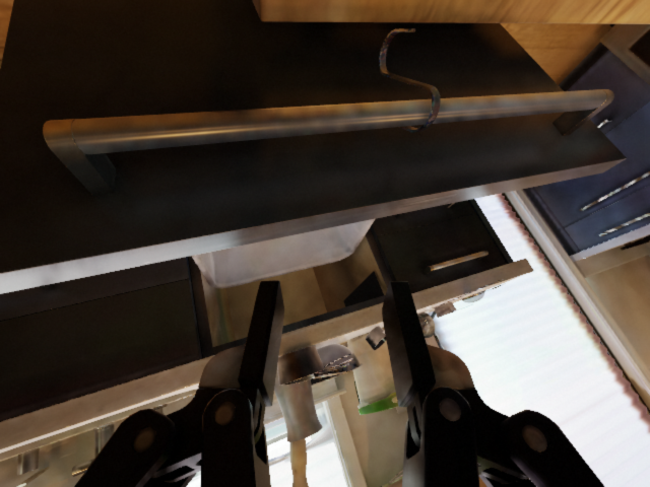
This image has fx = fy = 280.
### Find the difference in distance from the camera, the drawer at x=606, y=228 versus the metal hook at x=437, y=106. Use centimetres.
around 127.5 centimeters

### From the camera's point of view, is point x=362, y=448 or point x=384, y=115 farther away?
point x=362, y=448

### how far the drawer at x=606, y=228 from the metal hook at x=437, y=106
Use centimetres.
around 189.1 centimeters

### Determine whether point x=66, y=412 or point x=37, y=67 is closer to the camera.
point x=37, y=67

